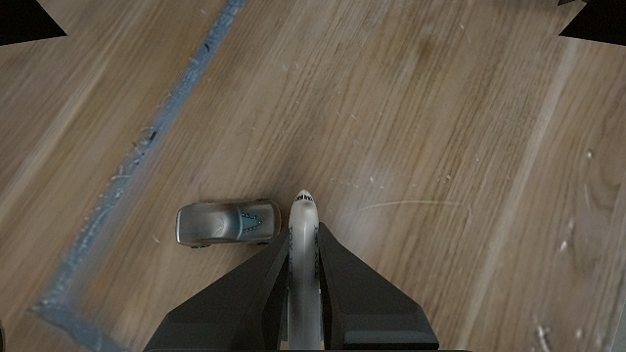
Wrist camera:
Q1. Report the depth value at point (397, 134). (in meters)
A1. approximately 0.198 m

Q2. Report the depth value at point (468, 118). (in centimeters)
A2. approximately 19.8 cm

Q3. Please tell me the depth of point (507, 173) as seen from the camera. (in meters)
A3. approximately 0.189 m

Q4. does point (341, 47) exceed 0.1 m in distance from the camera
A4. yes

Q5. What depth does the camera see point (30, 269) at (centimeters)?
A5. approximately 18.8 cm

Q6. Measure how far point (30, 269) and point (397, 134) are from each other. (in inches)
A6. approximately 14.9 in

